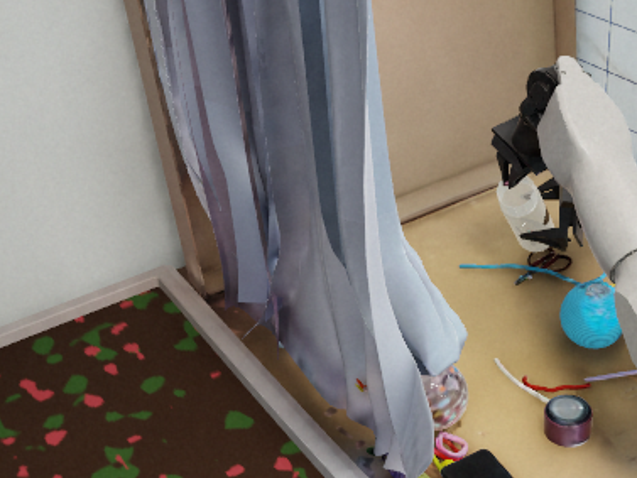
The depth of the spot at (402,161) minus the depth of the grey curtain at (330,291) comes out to 2.0ft.
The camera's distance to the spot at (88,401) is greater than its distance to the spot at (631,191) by 1.1ft.
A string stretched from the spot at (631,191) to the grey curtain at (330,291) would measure 1.4ft.
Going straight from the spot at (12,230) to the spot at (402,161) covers 2.4ft.
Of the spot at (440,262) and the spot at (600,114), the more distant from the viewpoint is the spot at (440,262).
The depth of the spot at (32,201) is 5.7ft.
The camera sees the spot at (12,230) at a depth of 5.7ft.
